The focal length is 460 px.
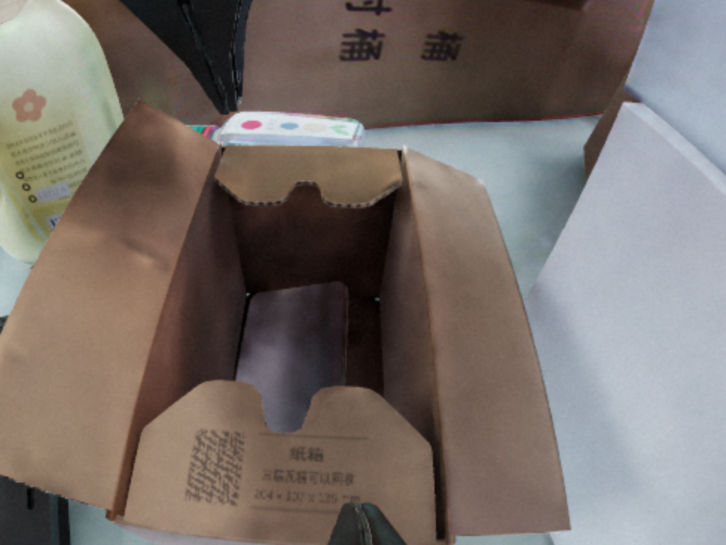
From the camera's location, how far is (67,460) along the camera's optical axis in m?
0.11

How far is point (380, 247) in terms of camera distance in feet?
1.03

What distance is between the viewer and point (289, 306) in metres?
0.32

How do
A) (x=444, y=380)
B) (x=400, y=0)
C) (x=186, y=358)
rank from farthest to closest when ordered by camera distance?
(x=400, y=0)
(x=186, y=358)
(x=444, y=380)

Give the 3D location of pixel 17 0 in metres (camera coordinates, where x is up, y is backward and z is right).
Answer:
(0.184, -0.201, -0.218)

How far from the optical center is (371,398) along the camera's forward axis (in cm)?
15.3

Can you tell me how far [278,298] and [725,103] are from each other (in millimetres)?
293

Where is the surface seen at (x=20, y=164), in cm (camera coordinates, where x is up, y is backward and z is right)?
(8.5, -26.6, -25.1)

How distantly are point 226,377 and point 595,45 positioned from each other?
57.6 cm

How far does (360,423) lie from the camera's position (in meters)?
0.15

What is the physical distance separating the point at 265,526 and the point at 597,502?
182mm

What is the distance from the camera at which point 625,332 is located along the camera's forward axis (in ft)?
0.59

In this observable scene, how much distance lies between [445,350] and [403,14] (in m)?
0.37

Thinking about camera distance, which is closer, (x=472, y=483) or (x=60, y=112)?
(x=472, y=483)

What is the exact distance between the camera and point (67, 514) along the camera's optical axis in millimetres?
221

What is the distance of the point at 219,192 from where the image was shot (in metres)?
0.25

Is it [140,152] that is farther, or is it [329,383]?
[329,383]

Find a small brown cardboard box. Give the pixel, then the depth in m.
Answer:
(156, 408), 0.159 m
